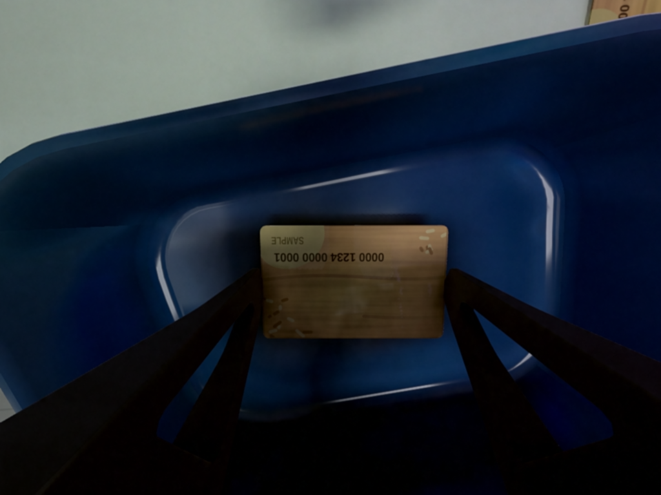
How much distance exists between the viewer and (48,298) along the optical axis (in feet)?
0.266

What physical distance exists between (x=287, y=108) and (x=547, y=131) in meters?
0.118

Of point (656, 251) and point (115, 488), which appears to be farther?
point (656, 251)

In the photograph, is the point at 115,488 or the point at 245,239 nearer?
the point at 115,488

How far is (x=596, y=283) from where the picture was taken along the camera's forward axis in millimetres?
106

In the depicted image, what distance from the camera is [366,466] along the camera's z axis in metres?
0.112

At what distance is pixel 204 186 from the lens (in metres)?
0.105

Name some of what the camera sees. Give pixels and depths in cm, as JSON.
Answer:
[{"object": "wood-patterned credit card", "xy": [358, 303], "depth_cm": 10.1}]

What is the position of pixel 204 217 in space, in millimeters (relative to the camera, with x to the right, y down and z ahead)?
(-70, -17, 117)

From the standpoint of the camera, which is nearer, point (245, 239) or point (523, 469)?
point (523, 469)

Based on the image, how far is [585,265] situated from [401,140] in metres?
0.117

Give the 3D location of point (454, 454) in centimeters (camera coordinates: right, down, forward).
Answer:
(6.4, 10.8, 11.0)

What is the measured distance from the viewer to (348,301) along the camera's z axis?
101 millimetres

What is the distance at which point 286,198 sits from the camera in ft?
0.376

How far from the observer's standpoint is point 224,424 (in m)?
0.069

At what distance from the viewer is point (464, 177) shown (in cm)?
11.2

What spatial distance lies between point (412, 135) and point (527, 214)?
0.279 ft

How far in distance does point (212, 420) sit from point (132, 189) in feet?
0.301
